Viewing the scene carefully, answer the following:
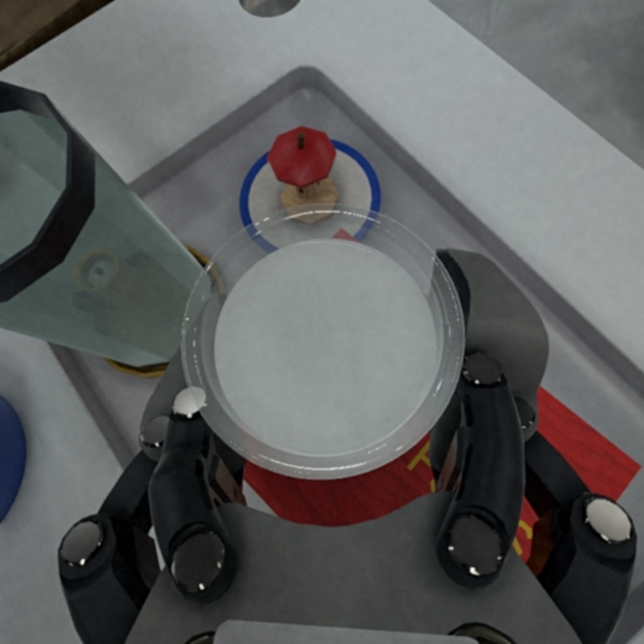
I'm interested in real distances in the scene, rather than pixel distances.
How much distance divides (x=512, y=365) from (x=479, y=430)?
2.4 cm

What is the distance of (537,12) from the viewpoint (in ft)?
4.20

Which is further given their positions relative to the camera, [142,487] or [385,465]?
[385,465]

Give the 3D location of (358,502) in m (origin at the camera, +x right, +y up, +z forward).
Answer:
(0.015, -0.075, 0.160)

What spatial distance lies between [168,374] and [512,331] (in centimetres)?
8.4

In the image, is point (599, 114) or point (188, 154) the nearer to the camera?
point (188, 154)

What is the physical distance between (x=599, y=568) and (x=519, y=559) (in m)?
0.02

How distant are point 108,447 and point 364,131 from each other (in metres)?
0.27

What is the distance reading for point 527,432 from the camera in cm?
8.4

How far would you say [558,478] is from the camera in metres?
0.08

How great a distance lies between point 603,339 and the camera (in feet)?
0.72

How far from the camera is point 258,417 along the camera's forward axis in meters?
0.08

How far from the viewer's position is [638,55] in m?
1.21

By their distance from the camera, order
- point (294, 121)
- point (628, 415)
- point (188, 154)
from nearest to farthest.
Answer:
point (628, 415) < point (188, 154) < point (294, 121)

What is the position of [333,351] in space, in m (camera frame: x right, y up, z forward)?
(0.002, -0.007, 0.085)

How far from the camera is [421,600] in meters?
0.06

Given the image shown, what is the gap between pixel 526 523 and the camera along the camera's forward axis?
154mm
